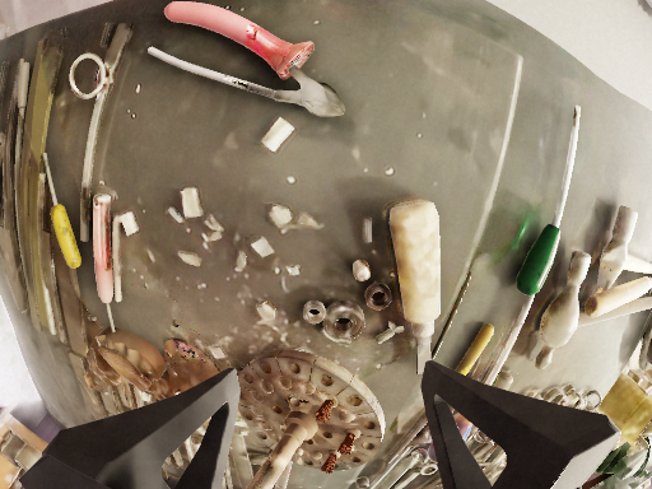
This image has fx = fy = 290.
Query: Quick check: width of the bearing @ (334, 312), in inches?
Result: 1.2
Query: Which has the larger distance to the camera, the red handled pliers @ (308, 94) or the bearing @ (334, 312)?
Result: bearing
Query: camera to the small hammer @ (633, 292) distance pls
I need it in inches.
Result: 7.2
